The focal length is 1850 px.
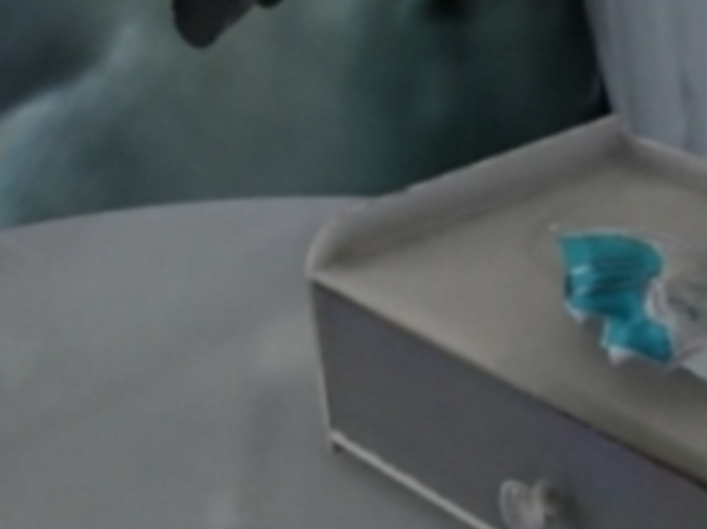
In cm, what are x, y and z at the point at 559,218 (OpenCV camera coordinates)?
(7.1, -1.6, 63.4)

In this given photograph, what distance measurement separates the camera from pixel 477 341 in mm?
553

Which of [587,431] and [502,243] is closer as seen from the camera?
[587,431]

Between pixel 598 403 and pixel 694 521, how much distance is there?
1.87 inches

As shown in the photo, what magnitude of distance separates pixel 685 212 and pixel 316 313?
13.0cm

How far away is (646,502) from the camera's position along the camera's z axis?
49.4 centimetres

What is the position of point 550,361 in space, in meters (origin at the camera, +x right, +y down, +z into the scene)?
(0.057, 0.028, 0.536)

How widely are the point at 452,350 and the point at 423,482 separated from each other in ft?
0.201

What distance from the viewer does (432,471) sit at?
1.932 ft

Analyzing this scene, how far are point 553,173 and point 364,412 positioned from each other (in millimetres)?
117

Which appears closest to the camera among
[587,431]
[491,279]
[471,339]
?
[587,431]

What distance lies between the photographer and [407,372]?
0.583 m

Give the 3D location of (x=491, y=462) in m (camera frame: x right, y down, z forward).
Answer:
(0.042, 0.060, 0.556)

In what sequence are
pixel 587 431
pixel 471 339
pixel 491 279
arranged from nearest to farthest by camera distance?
pixel 587 431
pixel 471 339
pixel 491 279

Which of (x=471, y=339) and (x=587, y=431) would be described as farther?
(x=471, y=339)

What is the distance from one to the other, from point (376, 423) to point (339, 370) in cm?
2.3

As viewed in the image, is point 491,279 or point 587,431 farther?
point 491,279

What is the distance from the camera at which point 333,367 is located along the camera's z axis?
2.049 feet

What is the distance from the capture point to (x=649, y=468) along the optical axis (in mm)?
488

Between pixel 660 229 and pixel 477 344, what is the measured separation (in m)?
0.099

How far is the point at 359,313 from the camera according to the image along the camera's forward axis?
0.598 metres

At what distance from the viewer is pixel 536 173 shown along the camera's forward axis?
0.659m

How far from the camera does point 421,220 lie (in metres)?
0.634
